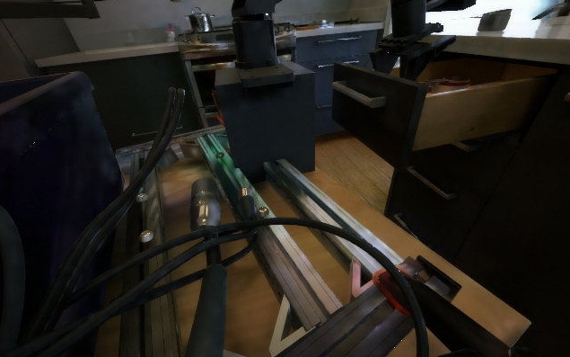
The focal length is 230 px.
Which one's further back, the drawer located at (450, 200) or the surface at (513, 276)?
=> I'd go with the drawer located at (450, 200).
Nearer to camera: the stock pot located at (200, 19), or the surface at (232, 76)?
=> The surface at (232, 76) is closer.
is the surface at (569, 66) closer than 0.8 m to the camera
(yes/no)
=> Yes.
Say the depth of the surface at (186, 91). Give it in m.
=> Looks like 1.551 m.
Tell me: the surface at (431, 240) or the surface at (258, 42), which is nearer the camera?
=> Looks like the surface at (258, 42).
